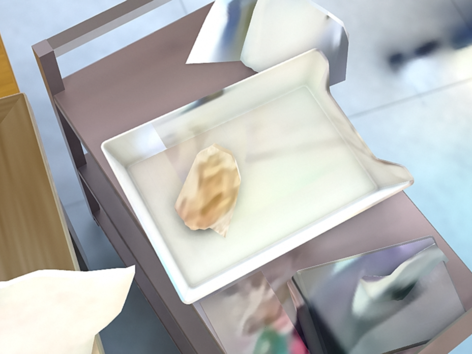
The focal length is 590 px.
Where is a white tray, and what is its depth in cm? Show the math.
Location: (280, 123)
Edges: (141, 225), (347, 117)
Size in pixels = √((347 - 141)² + (225 - 117)²) = 233 px
Actual size ≈ 35.0 cm
Depth = focal length × actual size / size in pixels = 590 × 35.0 / 233 = 88.6 cm
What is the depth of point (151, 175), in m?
0.847
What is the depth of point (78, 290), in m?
0.538
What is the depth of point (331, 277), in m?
0.740
